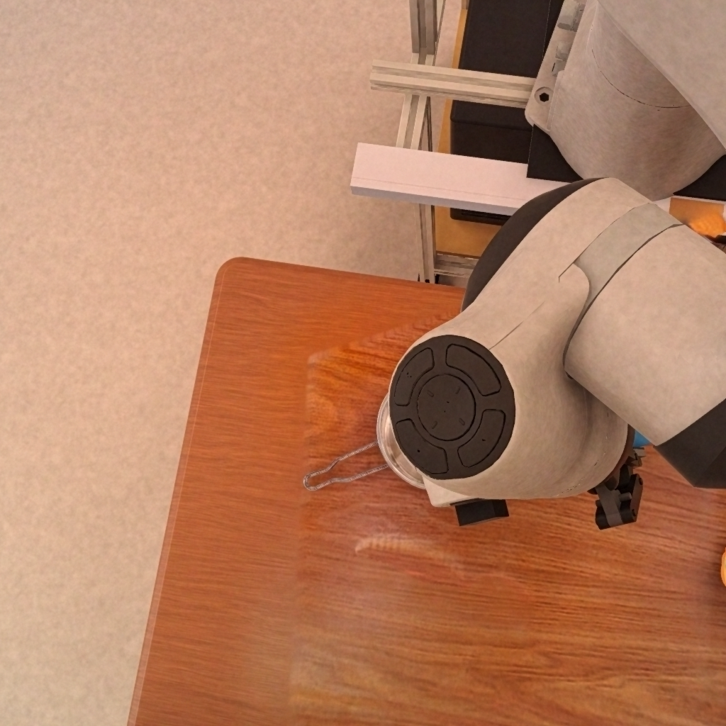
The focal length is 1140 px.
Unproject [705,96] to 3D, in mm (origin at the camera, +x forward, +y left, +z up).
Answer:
(411, -123, 96)

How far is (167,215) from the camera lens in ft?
5.455

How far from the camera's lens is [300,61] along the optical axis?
170.7 cm

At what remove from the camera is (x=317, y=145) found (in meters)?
1.672

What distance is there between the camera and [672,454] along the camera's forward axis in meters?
0.545

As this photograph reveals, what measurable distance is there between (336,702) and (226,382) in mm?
269

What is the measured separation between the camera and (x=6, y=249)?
166.8 cm

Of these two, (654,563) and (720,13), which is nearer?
(720,13)

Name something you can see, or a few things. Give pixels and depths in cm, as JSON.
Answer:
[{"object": "silver metal pan", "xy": [386, 450], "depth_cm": 89.9}]

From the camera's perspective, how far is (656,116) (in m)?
0.829

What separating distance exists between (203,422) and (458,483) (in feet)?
1.391

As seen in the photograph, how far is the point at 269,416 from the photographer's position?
93.3 cm

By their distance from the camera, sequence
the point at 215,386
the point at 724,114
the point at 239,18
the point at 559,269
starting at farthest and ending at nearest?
the point at 239,18
the point at 215,386
the point at 559,269
the point at 724,114

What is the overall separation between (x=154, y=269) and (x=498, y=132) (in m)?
0.642

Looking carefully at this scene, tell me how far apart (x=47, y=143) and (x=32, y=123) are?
1.66 inches

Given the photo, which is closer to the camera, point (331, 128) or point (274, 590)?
point (274, 590)

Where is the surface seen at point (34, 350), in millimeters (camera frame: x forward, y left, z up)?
(1628, 468, 18)

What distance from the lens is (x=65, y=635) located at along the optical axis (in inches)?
60.16
